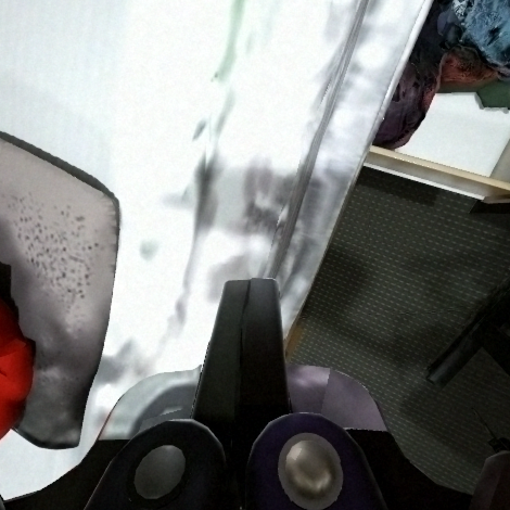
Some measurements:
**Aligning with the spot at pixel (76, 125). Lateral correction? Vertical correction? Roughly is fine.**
14 centimeters left, then 5 centimeters up

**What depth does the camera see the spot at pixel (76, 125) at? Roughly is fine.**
22 centimeters

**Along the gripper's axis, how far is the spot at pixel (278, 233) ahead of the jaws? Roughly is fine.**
14 centimeters

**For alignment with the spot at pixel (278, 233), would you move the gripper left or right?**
Right

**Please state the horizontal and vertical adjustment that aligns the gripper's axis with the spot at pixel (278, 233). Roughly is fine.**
2 centimeters right, then 3 centimeters down

